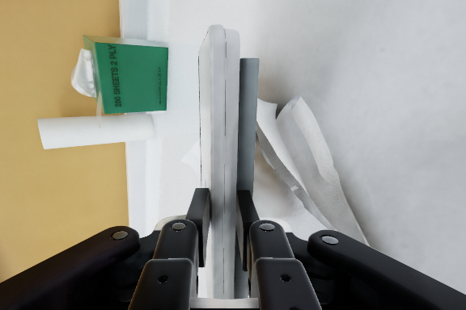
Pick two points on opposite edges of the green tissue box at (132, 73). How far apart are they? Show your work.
Physical span ≈ 12.2 cm
Opposite edges: (95, 80), (168, 68)
Span in pixels = √((168 − 95)² + (80 − 68)²) = 74 px
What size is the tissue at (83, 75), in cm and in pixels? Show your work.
Physical span ≈ 7.5 cm
Opposite edges: (83, 49), (83, 95)
Span in pixels = 95 − 49 = 46 px
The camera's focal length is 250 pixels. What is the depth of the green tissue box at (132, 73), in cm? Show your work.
Distance from the camera = focal length × physical span / span in pixels = 250 × 12.2 / 74 = 41.2 cm
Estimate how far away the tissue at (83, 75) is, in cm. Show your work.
Distance from the camera = focal length × physical span / span in pixels = 250 × 7.5 / 46 = 40.8 cm
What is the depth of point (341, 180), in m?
0.183
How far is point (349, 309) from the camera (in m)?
0.079
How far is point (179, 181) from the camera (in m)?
0.481
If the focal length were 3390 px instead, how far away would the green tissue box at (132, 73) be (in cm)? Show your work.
Distance from the camera = focal length × physical span / span in pixels = 3390 × 12.2 / 74 = 558.9 cm
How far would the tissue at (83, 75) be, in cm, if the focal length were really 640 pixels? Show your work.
Distance from the camera = focal length × physical span / span in pixels = 640 × 7.5 / 46 = 104.3 cm
